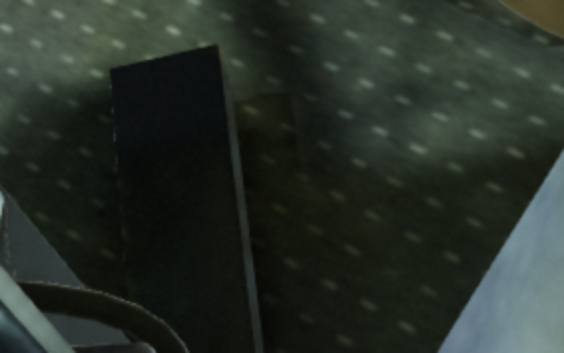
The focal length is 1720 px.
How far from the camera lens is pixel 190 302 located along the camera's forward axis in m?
0.96

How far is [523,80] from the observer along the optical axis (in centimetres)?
104.8

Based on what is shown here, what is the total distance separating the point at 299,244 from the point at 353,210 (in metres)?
0.04

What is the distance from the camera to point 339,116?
1066 mm

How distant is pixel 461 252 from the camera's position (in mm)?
1008

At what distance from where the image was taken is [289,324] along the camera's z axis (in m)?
1.01

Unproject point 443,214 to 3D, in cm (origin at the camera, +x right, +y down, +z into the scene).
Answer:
(9.6, 2.2, 102.1)

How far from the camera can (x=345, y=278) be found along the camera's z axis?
101.7cm

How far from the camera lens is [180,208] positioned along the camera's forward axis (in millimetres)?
986

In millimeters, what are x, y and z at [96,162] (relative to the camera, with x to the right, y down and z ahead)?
(-118, -9, 1090)

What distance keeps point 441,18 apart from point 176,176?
20.7 cm

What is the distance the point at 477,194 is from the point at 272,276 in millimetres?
132

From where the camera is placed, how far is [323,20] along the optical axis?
1099 millimetres

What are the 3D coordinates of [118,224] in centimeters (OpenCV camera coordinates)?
(-10.2, 3.0, 106.7)

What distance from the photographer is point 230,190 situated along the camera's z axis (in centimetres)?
98.4
